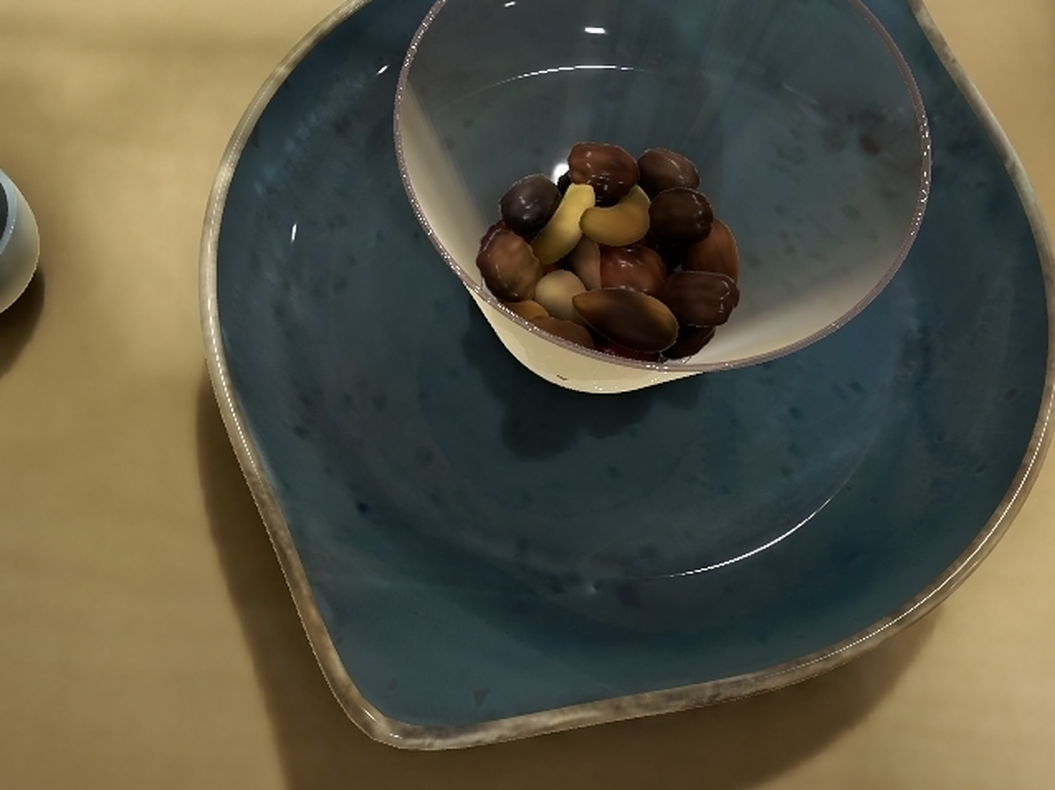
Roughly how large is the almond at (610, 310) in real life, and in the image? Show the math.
True span ~ 2.3 cm
Endpoints: (574, 296), (676, 337)
Span in pixels = sqrt((676 - 574)**2 + (337 - 296)**2) = 110 px
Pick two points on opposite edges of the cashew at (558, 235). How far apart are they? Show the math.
True span ~ 2.1 cm
Endpoints: (539, 264), (591, 187)
Span in pixels = sqrt((591 - 539)**2 + (264 - 187)**2) = 93 px
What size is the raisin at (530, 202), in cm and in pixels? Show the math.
True span ~ 1.5 cm
Endpoints: (508, 228), (550, 181)
Span in pixels = sqrt((550 - 508)**2 + (228 - 181)**2) = 63 px
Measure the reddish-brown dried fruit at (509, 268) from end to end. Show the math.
True span ~ 1.4 cm
Endpoints: (483, 249), (535, 287)
Span in pixels = sqrt((535 - 483)**2 + (287 - 249)**2) = 64 px
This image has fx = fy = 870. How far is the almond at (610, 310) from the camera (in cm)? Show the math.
Distance from the camera = focal length * true span / span in pixels = 870 * 2.3 / 110 = 18.2 cm
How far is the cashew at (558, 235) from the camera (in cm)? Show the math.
Distance from the camera = focal length * true span / span in pixels = 870 * 2.1 / 93 = 19.6 cm
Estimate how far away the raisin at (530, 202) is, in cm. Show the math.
Distance from the camera = focal length * true span / span in pixels = 870 * 1.5 / 63 = 20.7 cm
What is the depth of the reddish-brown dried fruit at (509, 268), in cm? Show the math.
Distance from the camera = focal length * true span / span in pixels = 870 * 1.4 / 64 = 19.0 cm
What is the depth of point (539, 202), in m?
0.194
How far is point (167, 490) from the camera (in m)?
0.203
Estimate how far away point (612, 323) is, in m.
0.183
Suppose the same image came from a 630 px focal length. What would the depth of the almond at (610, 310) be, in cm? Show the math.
Distance from the camera = focal length * true span / span in pixels = 630 * 2.3 / 110 = 13.2 cm
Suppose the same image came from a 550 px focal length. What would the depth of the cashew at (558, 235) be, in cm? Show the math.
Distance from the camera = focal length * true span / span in pixels = 550 * 2.1 / 93 = 12.4 cm
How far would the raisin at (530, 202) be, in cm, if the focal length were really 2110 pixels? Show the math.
Distance from the camera = focal length * true span / span in pixels = 2110 * 1.5 / 63 = 50.2 cm
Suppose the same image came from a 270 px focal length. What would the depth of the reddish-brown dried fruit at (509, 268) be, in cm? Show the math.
Distance from the camera = focal length * true span / span in pixels = 270 * 1.4 / 64 = 5.9 cm
